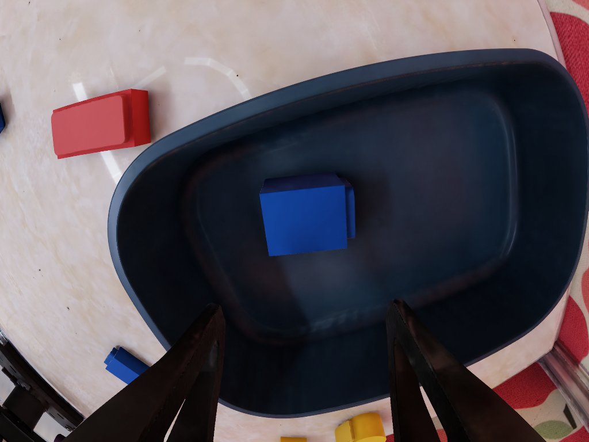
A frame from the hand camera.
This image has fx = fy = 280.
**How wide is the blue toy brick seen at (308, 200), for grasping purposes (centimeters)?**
4.3cm

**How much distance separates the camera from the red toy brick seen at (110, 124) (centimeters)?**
11.8cm

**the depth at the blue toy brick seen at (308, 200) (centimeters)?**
12.5cm

